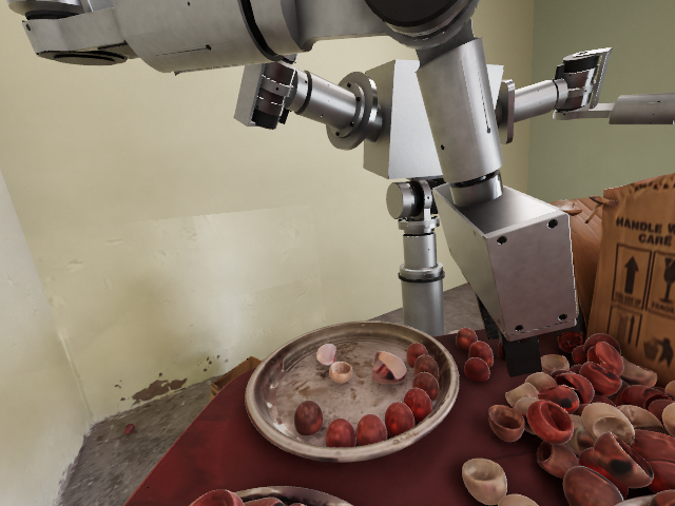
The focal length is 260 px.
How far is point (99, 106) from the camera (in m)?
1.20
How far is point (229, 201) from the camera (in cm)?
152.5
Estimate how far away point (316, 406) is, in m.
0.29
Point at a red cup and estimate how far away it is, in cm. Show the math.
Location: (545, 427)
Endpoints: (536, 435), (563, 409)
Size in pixels = √((563 − 536)² + (435 − 409)²) = 37 px
Real size ≈ 3.4 cm
Depth = focal length × real size / size in pixels = 260 × 3.4 / 37 = 23.9 cm
